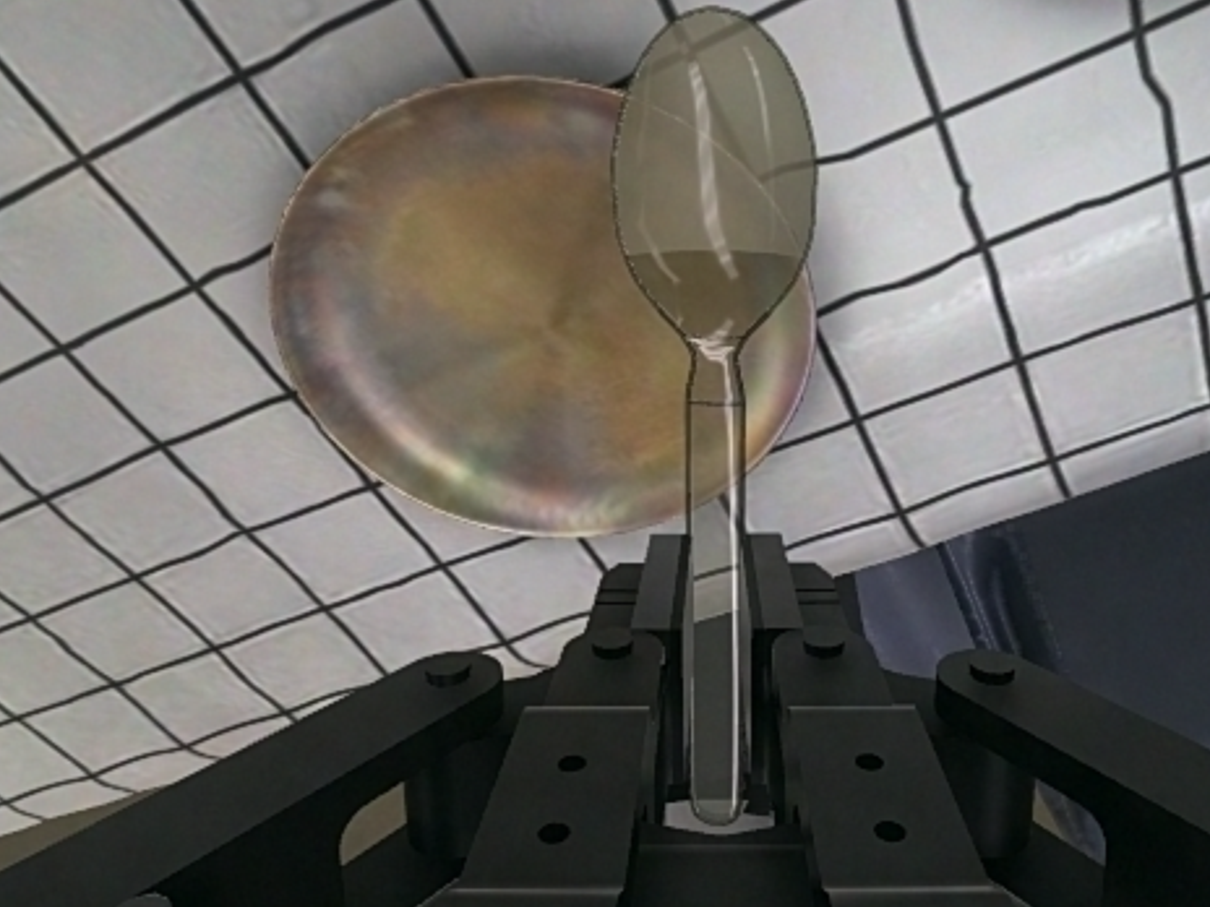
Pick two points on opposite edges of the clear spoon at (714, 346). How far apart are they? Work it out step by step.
Real size ≈ 13.2 cm
Edges: (714, 5), (714, 826)
Apparent size = 826 − 5 = 821 px
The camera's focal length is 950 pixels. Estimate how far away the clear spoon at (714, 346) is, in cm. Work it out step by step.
Distance = focal length × real size / apparent size = 950 × 13.2 / 821 = 15.3 cm
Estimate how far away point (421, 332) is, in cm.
25.1
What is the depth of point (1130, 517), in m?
0.45
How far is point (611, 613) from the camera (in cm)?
13.4
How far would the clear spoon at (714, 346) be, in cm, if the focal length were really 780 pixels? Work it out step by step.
Distance = focal length × real size / apparent size = 780 × 13.2 / 821 = 12.5 cm
